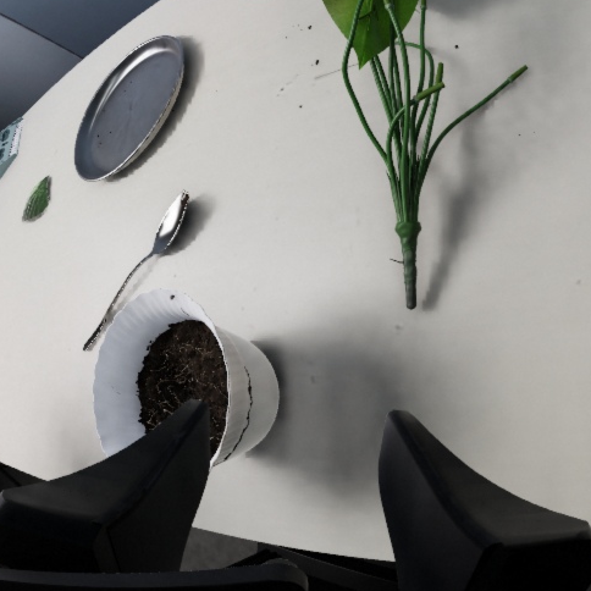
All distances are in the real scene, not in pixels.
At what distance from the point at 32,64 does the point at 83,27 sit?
0.20 metres

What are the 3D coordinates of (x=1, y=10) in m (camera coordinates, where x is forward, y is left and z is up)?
(0.770, 0.745, 0.729)

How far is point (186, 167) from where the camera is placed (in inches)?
15.46

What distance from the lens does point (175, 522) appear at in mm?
87

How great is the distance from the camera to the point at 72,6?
0.82 m

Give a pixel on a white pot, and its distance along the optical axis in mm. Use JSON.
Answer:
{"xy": [119, 369], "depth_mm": 277}

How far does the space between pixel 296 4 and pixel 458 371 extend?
372mm

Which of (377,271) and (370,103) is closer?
(377,271)

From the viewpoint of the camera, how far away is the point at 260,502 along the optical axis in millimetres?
283

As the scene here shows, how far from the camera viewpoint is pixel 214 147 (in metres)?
0.38

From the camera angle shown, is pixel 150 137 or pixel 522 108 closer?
pixel 522 108

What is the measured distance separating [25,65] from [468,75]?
1.22 meters

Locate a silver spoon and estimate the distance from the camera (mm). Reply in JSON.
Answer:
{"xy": [166, 226], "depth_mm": 385}

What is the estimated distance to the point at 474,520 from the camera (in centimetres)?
5.9

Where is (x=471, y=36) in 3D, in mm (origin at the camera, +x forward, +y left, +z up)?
(267, -127, 194)

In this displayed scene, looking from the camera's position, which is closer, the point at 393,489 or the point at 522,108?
the point at 393,489

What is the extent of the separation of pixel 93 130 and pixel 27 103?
0.83 meters

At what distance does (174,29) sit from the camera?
479 millimetres

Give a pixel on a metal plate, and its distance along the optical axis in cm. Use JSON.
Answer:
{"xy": [112, 112], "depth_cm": 50.2}

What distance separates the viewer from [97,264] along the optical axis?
0.44 meters
